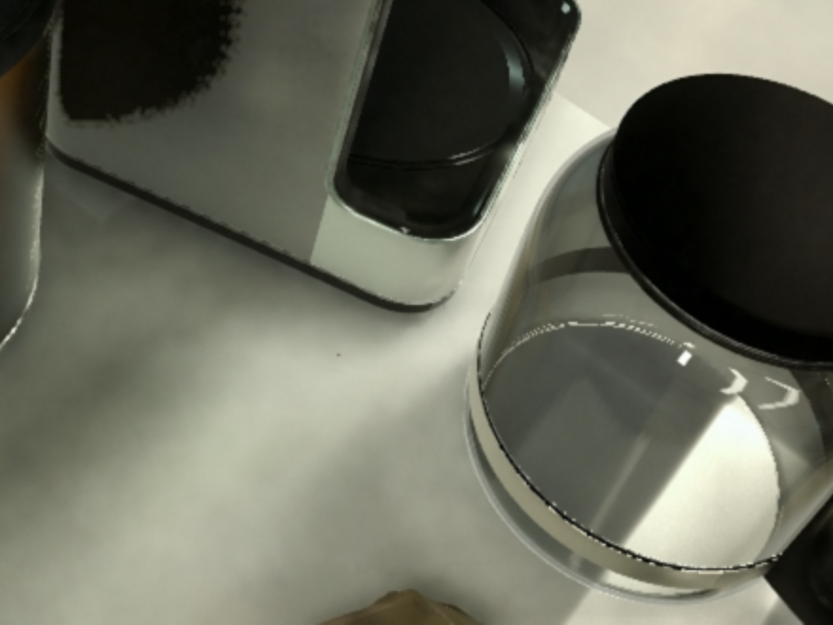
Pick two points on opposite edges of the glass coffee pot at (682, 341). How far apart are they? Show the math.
True size ≈ 18.8 cm
Opposite edges: (729, 74), (729, 596)
Size in the image = 596 − 74 = 522 px
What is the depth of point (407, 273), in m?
0.585
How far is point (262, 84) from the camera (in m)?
0.547
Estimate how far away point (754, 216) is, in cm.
45.7
